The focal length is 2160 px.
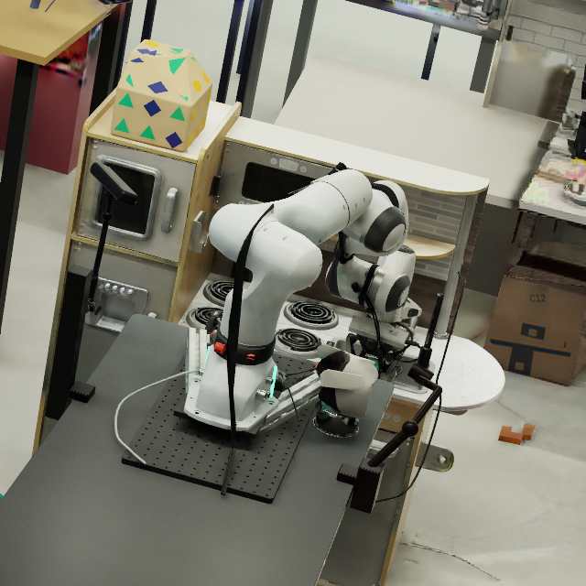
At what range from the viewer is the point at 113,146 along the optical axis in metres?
4.84

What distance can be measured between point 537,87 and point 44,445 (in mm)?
3021

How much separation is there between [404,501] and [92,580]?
4.584 ft

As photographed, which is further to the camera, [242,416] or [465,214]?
[465,214]

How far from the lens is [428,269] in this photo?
5195mm

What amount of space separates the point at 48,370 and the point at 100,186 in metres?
0.50

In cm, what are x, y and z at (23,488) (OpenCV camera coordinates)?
(-50.1, 36.3, 400.6)

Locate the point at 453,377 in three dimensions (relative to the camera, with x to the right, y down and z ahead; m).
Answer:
(0.378, 0.199, 5.070)

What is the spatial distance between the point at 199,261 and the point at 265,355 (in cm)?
87.1

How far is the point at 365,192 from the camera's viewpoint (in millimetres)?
4370

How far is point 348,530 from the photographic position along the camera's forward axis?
16.761 feet

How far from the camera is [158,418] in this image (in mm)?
4313

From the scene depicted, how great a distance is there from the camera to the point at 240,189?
16.624 feet

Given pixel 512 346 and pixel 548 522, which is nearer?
pixel 548 522

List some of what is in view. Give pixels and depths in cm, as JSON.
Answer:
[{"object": "orange bracket", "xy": [517, 438], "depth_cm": 604.8}, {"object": "off-white rounded shell", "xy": [350, 401], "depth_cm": 432.9}, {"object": "beige block", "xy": [170, 108], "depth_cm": 478.8}]

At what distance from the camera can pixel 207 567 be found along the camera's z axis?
12.738ft

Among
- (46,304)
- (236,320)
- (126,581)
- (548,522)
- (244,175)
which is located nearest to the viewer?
(126,581)

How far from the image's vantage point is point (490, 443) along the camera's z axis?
6025 millimetres
